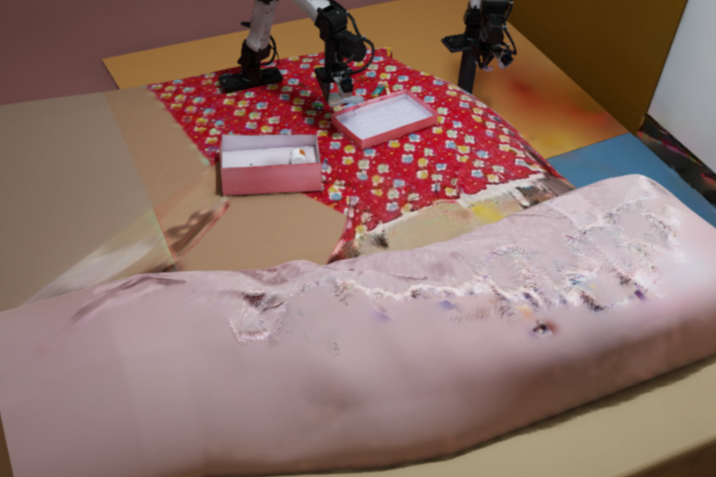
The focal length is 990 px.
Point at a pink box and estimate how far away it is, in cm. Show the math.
Position in the image: (278, 157)
Edge pixels: (220, 165), (320, 160)
Size in pixels = sqrt((320 - 220)**2 + (165 - 160)**2) = 100 px
Actual size ~ 28.3 cm
Depth = focal length * actual size / size in pixels = 990 * 28.3 / 100 = 280.2 cm
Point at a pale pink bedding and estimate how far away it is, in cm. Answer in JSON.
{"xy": [423, 373], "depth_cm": 217.7}
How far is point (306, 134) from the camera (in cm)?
300.9
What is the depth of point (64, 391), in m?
2.015
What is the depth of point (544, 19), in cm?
438.3
